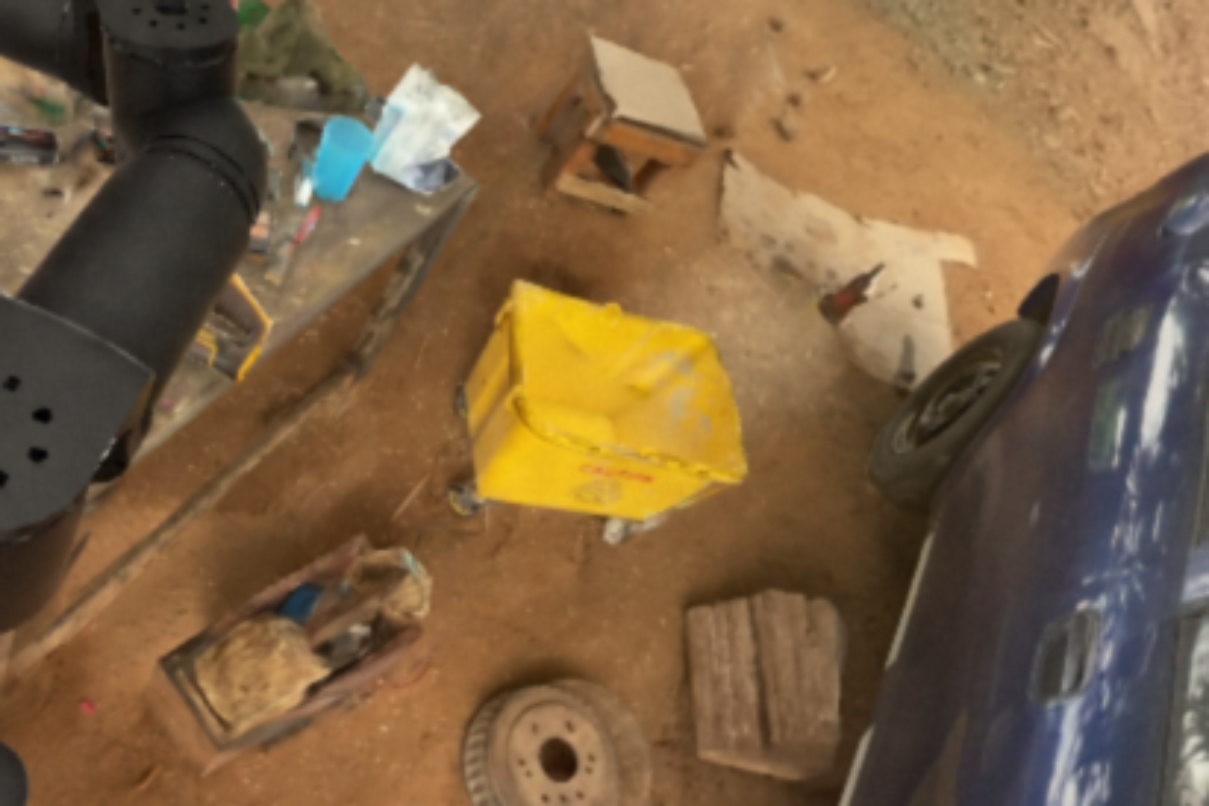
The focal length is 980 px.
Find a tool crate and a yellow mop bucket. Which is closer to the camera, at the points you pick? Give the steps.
Tool crate: pixel (201, 713), depth: about 143.6 cm
Yellow mop bucket: pixel (604, 419), depth: about 222.5 cm
Comparison: 143.6 < 222.5
Closer to the camera: tool crate
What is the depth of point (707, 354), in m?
2.101
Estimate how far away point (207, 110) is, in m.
0.577
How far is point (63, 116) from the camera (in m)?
1.210
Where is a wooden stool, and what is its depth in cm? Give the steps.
Pixel: (628, 107)
Edge pixels: (550, 107), (693, 163)
Size in the image = sqrt((693 - 550)^2 + (163 - 107)^2) = 154 px
Actual size: about 42.9 cm
Distance from the camera = focal length * actual size / size in the image = 980 * 42.9 / 154 = 273.0 cm
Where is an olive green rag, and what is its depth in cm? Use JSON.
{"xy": [277, 63], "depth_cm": 139.0}
